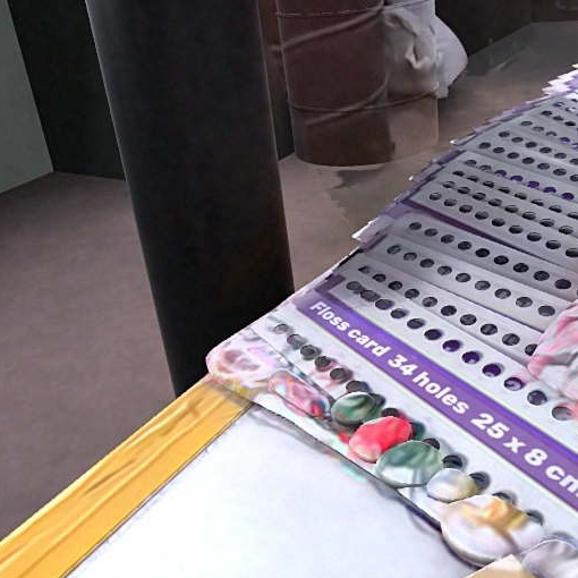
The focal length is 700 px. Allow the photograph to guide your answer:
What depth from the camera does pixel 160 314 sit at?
61.6 cm

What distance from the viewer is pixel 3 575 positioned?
301mm

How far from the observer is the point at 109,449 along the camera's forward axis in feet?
4.63

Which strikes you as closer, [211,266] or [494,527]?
[494,527]

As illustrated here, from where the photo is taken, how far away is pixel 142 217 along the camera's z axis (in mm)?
568

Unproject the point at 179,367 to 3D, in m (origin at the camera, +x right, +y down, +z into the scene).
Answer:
(-0.098, 0.071, 0.628)

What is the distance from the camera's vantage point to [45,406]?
1.57 m

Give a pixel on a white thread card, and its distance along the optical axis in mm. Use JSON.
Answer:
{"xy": [559, 257], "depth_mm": 441}

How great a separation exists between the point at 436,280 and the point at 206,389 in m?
0.15

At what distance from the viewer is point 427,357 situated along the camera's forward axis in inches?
14.85

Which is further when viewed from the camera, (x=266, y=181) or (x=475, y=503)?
(x=266, y=181)

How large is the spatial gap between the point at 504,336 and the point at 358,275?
0.338ft

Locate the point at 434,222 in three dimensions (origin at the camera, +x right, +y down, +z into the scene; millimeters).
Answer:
(100, -46, 488)

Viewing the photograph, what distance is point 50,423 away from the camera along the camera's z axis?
4.959ft

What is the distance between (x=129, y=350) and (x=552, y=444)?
4.984 feet

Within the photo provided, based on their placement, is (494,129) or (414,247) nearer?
(414,247)

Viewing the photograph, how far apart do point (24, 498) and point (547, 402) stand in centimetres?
120.4

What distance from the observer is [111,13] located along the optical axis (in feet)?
1.59
